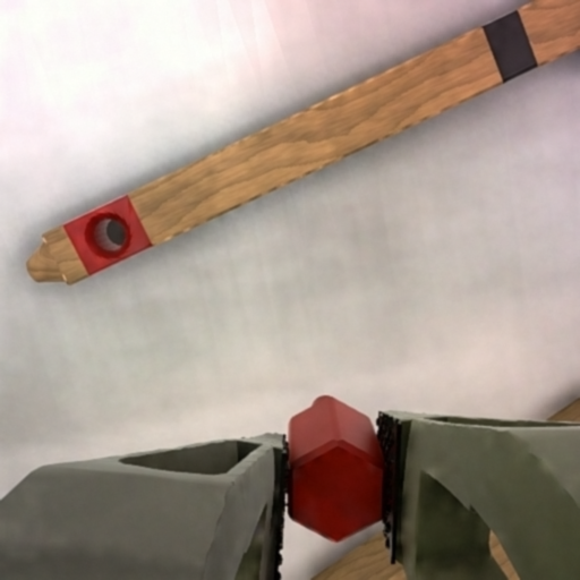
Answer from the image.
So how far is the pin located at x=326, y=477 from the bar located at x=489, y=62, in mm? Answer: Approximately 119 millimeters.
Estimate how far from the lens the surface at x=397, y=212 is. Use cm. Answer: 19.6 centimeters.
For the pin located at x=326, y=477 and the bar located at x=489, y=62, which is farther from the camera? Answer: That's the bar.
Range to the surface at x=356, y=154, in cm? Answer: It's roughly 19.2 centimeters from the lens.
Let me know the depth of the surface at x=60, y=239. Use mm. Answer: Approximately 172 millimeters.
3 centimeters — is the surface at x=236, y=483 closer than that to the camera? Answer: No.
